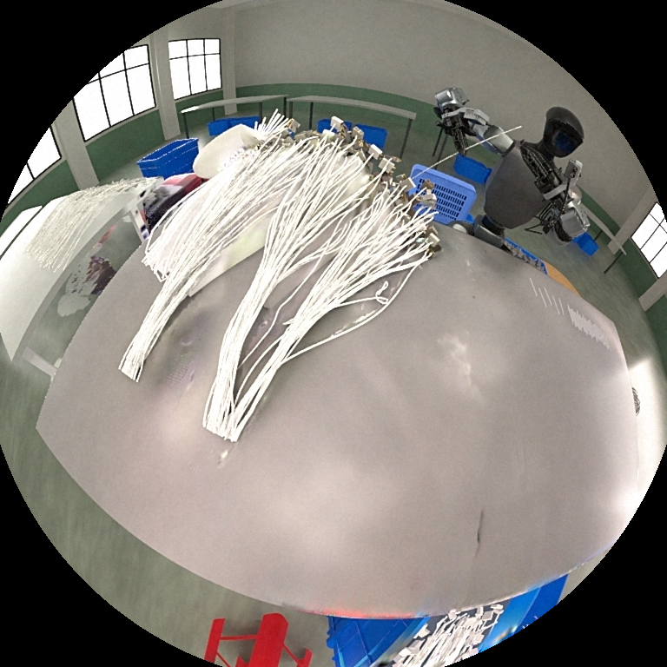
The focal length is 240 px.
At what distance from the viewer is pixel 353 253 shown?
1.519 feet

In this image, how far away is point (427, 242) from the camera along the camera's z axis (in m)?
0.541

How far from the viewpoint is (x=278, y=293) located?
17.35 inches

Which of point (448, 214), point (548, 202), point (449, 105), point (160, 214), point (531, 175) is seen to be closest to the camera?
point (449, 105)

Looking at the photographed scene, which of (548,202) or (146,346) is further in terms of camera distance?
(548,202)

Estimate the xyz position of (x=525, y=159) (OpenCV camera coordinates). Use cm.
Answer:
(36.6, -33.2, 26.9)

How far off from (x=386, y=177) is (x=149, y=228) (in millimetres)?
1289

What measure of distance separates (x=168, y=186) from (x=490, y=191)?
4.879 feet

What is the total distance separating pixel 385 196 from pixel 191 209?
17.34 inches

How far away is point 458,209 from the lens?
126.2 centimetres

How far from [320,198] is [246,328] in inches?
11.36

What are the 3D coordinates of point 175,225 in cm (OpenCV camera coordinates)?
(-32.2, -22.1, 38.7)

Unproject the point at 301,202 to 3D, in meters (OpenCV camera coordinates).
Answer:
(-0.061, -0.250, 0.414)

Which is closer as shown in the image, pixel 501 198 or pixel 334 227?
pixel 334 227

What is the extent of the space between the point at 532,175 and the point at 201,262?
87.7 centimetres

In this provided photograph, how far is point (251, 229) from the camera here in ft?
1.549

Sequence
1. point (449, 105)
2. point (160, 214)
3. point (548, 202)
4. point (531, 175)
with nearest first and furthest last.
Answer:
1. point (449, 105)
2. point (531, 175)
3. point (548, 202)
4. point (160, 214)

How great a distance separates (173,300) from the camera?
1.307 ft

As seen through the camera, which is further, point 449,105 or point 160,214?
point 160,214

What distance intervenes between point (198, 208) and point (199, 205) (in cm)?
1.1

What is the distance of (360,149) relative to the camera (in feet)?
1.477

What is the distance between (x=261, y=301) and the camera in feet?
1.229

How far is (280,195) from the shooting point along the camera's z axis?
1.587 ft
